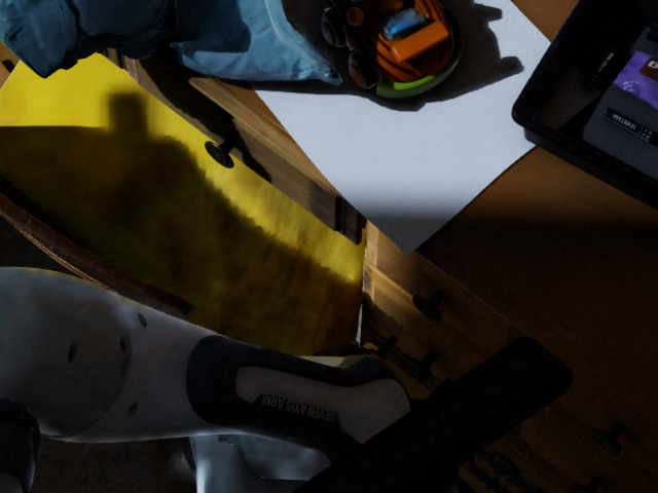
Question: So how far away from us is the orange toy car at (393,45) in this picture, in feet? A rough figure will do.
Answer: 6 ft.

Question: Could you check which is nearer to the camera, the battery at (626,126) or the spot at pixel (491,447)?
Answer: The battery at (626,126).

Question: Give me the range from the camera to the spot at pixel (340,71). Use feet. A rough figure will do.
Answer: 6 ft.

